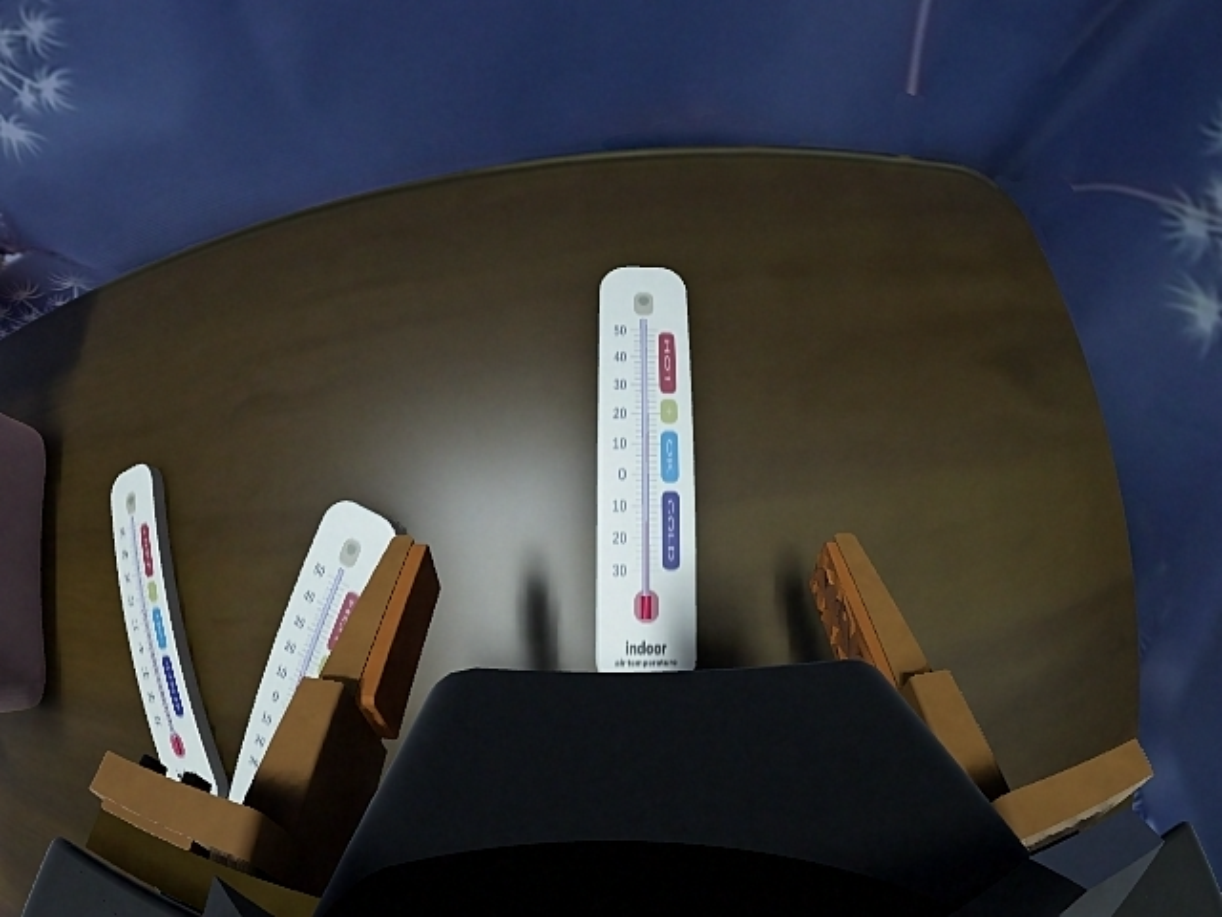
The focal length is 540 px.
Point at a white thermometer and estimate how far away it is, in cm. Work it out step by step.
Location: (653, 488)
Edge pixels: (598, 469), (694, 469)
Span in pixels = 694 - 598 = 96 px
Actual span ~ 3.0 cm
Distance = focal length * actual span / span in pixels = 540 * 3.0 / 96 = 16.9 cm
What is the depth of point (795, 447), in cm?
18.1
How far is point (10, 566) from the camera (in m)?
0.142
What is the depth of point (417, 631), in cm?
8.7
